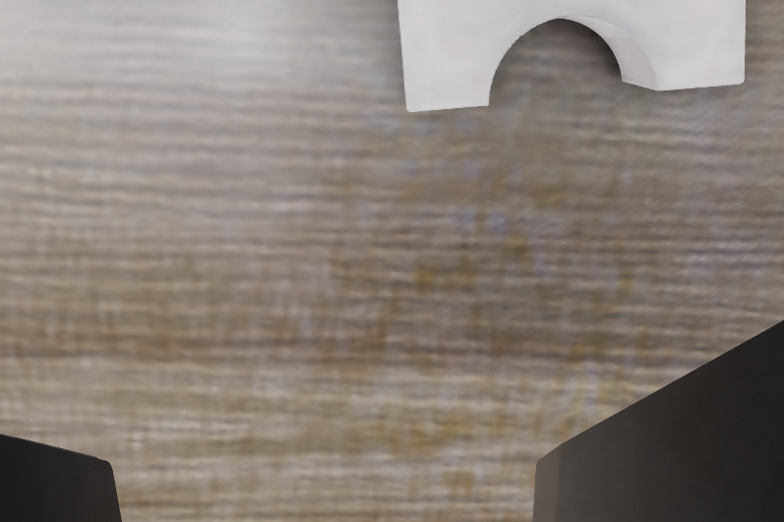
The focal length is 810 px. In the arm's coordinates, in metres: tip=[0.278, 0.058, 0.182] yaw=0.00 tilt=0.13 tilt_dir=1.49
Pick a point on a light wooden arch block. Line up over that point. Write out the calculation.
Light wooden arch block: at (462, 37)
Going straight down, the gripper lands at: (371, 272)
Error right in the image ≈ 0.019 m
Error up in the image ≈ 0.053 m
Image right, in the arm's axes = (cos(yaw), sin(yaw)) = (cos(0.00), sin(0.00)) = (1.000, 0.000)
Image up, in the arm's axes = (-sin(yaw), cos(yaw)) = (0.000, 1.000)
Move = error right × image right + error up × image up = 0.019 × (1.000, 0.000) + 0.053 × (0.000, 1.000) = (0.019, 0.053) m
New position = tip + move = (0.278, 0.058) + (0.019, 0.053) = (0.297, 0.111) m
Distance to move = √(0.019² + 0.053²) = 0.056 m
Lined up before the move (within 0.02 m)? 0.056 ≥ 0.02, so no
